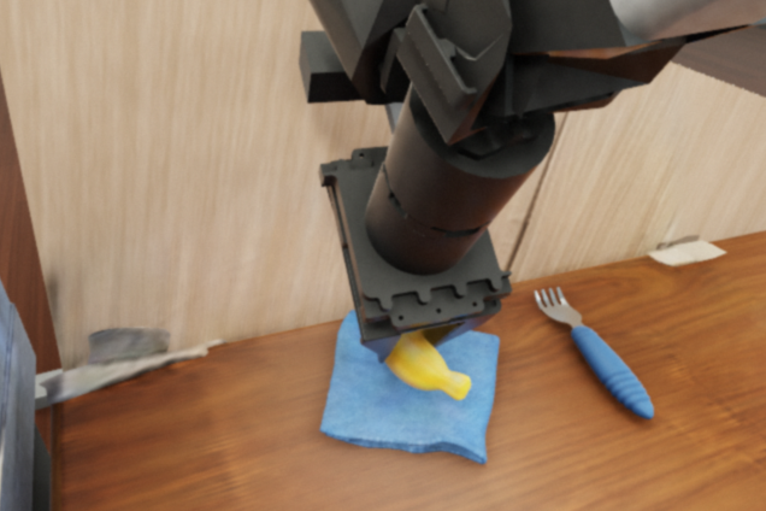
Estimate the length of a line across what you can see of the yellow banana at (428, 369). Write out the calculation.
Real size ~ 2.4 cm
Edges: (413, 387), (441, 356)
Size in pixels = sqrt((441 - 413)**2 + (387 - 356)**2) = 42 px
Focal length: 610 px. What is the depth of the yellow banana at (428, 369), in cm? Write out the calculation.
Distance = focal length * real size / size in pixels = 610 * 2.4 / 42 = 34.9 cm
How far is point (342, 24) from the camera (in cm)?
23.8
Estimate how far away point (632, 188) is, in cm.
52.0
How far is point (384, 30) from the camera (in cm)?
22.3
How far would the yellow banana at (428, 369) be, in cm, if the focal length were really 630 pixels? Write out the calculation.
Distance = focal length * real size / size in pixels = 630 * 2.4 / 42 = 36.0 cm
